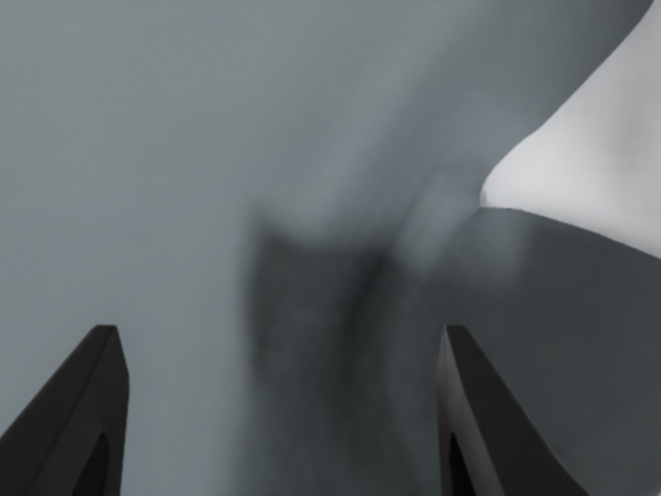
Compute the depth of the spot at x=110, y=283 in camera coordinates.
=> 18.2 cm.
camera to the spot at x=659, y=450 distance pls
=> 18.7 cm.
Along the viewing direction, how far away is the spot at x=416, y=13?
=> 16.0 cm.
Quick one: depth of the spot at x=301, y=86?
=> 16.9 cm.
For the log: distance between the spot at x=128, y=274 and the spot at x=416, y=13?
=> 8.0 cm.
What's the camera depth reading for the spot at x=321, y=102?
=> 16.6 cm.
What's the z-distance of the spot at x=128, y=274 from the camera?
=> 18.1 cm.
